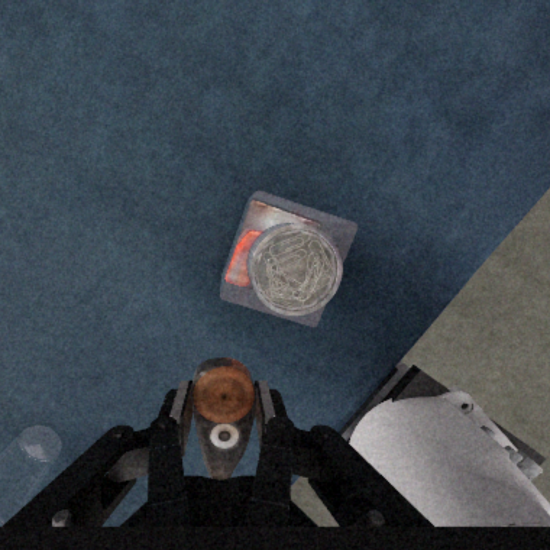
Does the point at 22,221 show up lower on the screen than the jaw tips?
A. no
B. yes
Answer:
A. no
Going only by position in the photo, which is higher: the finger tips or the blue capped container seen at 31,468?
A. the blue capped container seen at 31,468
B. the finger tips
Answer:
B. the finger tips
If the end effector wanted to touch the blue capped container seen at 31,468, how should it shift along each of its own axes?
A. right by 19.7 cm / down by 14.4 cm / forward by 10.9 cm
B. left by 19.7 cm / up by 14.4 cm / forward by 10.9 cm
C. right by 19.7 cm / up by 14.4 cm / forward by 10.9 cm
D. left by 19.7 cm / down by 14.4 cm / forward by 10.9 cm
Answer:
D. left by 19.7 cm / down by 14.4 cm / forward by 10.9 cm
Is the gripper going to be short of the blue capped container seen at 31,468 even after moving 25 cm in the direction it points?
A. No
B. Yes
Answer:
A. No
